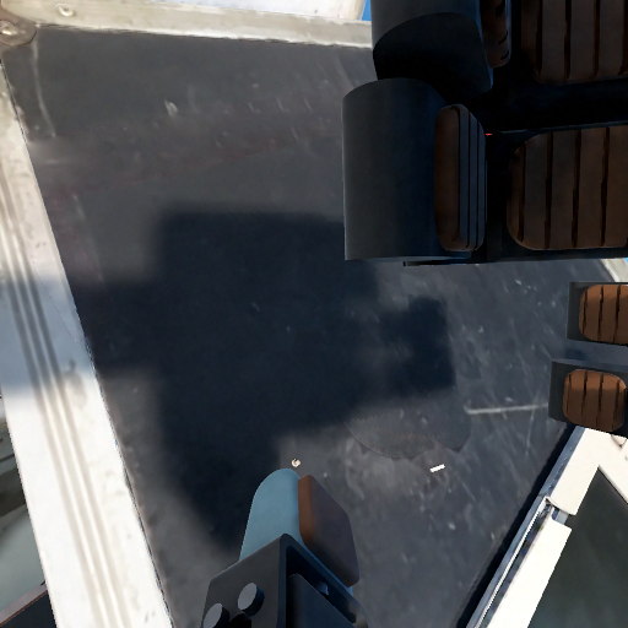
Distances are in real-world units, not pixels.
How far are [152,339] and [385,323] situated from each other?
13.4 cm

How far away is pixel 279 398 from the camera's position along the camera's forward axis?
0.194m

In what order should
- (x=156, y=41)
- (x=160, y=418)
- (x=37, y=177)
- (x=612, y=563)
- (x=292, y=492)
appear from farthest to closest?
(x=156, y=41) > (x=612, y=563) > (x=37, y=177) > (x=160, y=418) > (x=292, y=492)

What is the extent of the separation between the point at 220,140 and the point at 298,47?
0.131m

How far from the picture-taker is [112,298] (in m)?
0.184

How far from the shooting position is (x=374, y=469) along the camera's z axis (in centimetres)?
19.8

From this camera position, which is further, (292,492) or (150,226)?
(150,226)

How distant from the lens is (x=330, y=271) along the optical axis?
234 mm

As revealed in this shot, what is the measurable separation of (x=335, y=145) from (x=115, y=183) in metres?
0.153

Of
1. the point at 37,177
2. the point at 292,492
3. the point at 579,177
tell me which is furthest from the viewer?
the point at 37,177

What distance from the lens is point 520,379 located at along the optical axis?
256 millimetres

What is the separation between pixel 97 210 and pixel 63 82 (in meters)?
0.088

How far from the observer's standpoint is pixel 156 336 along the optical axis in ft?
0.605

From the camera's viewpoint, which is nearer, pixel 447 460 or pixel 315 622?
pixel 315 622

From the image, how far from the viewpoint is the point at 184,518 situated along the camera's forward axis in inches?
6.35

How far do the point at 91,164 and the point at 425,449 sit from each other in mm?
244

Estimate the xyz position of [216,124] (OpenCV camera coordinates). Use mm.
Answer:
(-64, -124, 246)

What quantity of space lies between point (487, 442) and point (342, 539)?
0.586ft

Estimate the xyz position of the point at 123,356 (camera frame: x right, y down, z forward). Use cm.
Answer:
(-9.0, 2.0, 17.6)

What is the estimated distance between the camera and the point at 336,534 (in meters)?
0.082

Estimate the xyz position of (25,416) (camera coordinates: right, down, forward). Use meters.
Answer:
(-0.119, 0.042, 0.154)

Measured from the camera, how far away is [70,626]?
13.6 cm

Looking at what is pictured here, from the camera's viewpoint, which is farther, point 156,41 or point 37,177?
point 156,41
